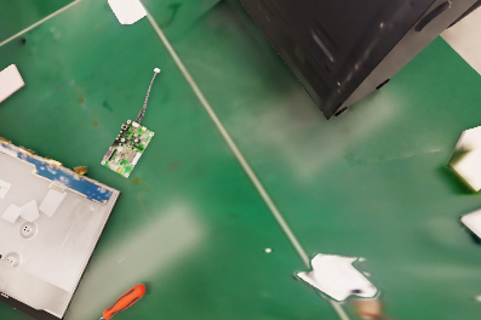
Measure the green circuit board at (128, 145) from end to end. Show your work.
True span ~ 11.4 cm
Opposite edges: (114, 170), (140, 126)
Span in the image = sqrt((140 - 114)**2 + (170 - 126)**2) = 51 px
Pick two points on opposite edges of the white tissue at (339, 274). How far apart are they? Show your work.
True span ~ 13.4 cm
Opposite edges: (313, 259), (373, 295)
Span in the image = sqrt((373 - 313)**2 + (295 - 259)**2) = 70 px
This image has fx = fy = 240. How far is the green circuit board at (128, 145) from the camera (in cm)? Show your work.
Depth = focal length * true span / span in the image = 240 * 11.4 / 51 = 53.6 cm
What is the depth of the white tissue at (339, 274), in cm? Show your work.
Depth = focal length * true span / span in the image = 240 * 13.4 / 70 = 45.9 cm
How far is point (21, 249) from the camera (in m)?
0.500
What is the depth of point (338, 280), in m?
0.480
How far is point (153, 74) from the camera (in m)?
0.579
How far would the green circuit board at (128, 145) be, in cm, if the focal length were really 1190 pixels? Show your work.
Depth = focal length * true span / span in the image = 1190 * 11.4 / 51 = 266.0 cm
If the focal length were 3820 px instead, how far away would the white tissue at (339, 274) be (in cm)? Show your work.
Depth = focal length * true span / span in the image = 3820 * 13.4 / 70 = 731.3 cm
